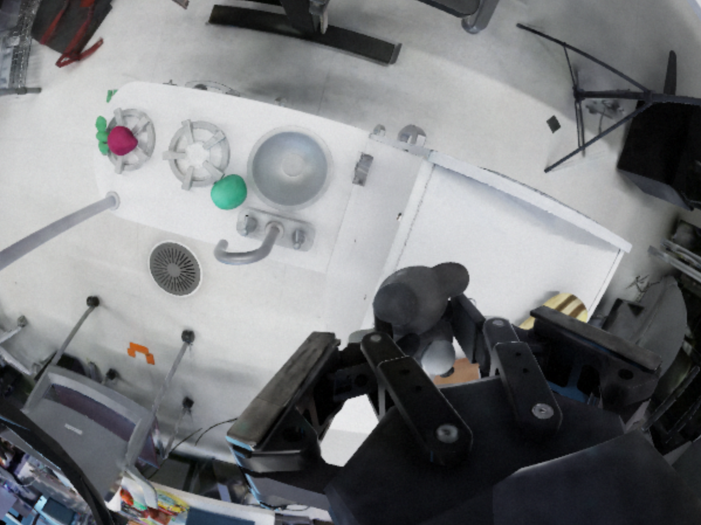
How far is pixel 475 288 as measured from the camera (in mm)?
273

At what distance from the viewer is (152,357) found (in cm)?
131.1

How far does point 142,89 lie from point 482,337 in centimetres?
71.0

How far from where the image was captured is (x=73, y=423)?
690 mm

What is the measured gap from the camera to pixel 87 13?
0.646m

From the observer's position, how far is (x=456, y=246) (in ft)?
0.839

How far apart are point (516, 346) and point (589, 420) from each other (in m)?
0.036

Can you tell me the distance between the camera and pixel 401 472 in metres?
0.063

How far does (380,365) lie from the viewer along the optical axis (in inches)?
3.84

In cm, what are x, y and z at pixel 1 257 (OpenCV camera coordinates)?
(-50.0, -0.4, 27.4)

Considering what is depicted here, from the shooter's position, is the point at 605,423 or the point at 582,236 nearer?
the point at 605,423

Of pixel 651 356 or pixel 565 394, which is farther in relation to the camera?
pixel 565 394

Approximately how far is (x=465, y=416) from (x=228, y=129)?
61.3 cm

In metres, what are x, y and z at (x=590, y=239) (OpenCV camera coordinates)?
(0.236, -0.022, 0.260)

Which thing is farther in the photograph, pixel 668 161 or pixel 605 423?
pixel 668 161

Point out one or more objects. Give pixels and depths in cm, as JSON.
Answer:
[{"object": "green ball", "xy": [227, 186], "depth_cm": 54.1}, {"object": "grey tap", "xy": [259, 253], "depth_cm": 49.8}, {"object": "toy sink bowl", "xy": [295, 164], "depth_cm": 64.2}, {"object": "plush beet", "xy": [124, 137], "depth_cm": 48.1}, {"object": "small grey toy animal", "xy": [428, 315], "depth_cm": 14.4}]

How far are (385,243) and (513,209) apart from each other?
112 millimetres

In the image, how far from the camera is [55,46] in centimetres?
66.2
